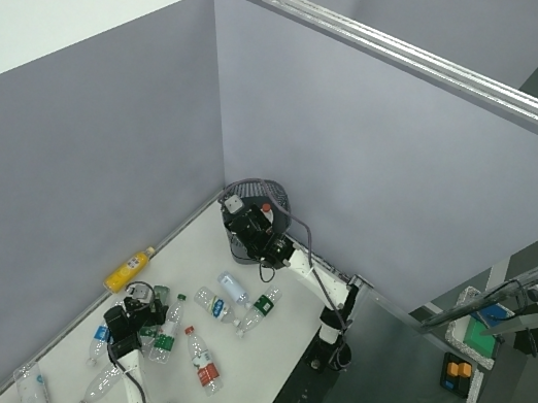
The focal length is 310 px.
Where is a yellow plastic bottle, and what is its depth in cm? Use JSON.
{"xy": [120, 276], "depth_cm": 116.6}
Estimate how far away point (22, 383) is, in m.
0.956
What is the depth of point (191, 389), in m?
1.034
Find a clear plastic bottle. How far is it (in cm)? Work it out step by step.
Pixel: (207, 375)
Endpoints: (188, 331), (216, 393)
Size in pixels = √((216 - 188)² + (393 - 331)²) = 68 px
Physical size ≈ 21.7 cm
Distance from the camera = focal length × physical size / size in pixels = 310 × 21.7 / 68 = 98.9 cm
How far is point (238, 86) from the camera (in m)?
1.018
